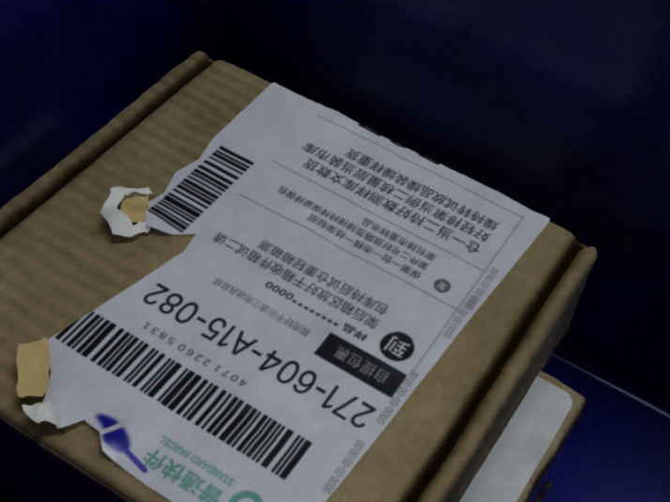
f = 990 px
please estimate depth for the surface at x=327, y=377
Answer:
The distance between the lens and the surface at x=327, y=377 is 189 mm.
Give me the range from the camera to the surface at x=151, y=275.
Answer:
The camera is separated from the surface at x=151, y=275 by 202 mm.
Distance from camera: which is greater, the surface at x=311, y=479 or the surface at x=527, y=478?
Answer:
Given the surface at x=311, y=479 and the surface at x=527, y=478, the farther one from the lens is the surface at x=527, y=478.
